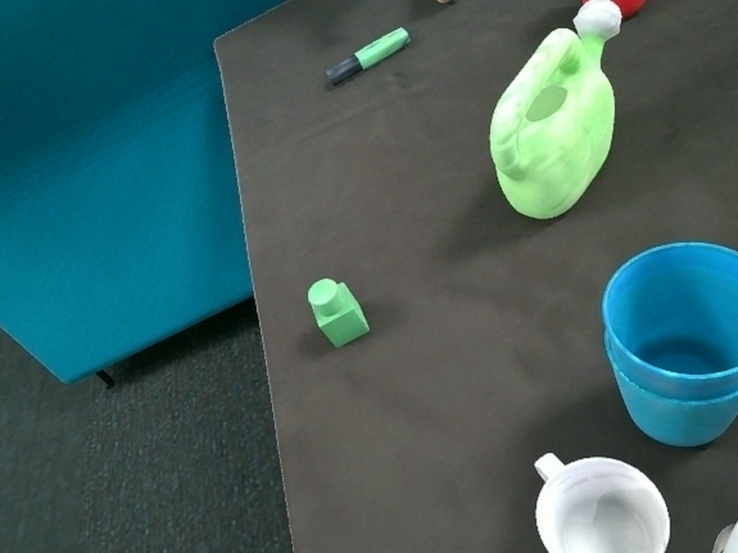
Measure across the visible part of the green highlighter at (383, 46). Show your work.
True size ~ 6.4 cm
Edge pixels: (359, 61), (406, 33)
Size in the image = sqrt((406 - 359)**2 + (61 - 33)**2) = 55 px
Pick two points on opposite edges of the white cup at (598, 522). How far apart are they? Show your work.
True size ~ 6.3 cm
Edge pixels: (536, 522), (669, 522)
Size in the image = 669 - 536 = 133 px
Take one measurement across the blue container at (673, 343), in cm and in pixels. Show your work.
True size ~ 7.9 cm
Edge pixels: (693, 242), (693, 399)
Size in the image = 399 - 242 = 157 px
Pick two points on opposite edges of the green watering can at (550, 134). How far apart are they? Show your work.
True size ~ 13.6 cm
Edge pixels: (545, 217), (558, 28)
Size in the image = sqrt((558 - 545)**2 + (217 - 28)**2) = 189 px
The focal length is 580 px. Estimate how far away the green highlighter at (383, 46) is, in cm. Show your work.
Depth = focal length * true size / size in the image = 580 * 6.4 / 55 = 67.5 cm
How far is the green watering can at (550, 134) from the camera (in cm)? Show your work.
Depth = focal length * true size / size in the image = 580 * 13.6 / 189 = 41.7 cm
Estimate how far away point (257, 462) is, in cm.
111.9
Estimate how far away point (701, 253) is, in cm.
29.5
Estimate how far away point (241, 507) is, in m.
1.077
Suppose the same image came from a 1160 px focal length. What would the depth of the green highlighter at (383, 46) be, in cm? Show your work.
Depth = focal length * true size / size in the image = 1160 * 6.4 / 55 = 135.0 cm
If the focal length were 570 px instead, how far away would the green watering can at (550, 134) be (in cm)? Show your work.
Depth = focal length * true size / size in the image = 570 * 13.6 / 189 = 41.0 cm
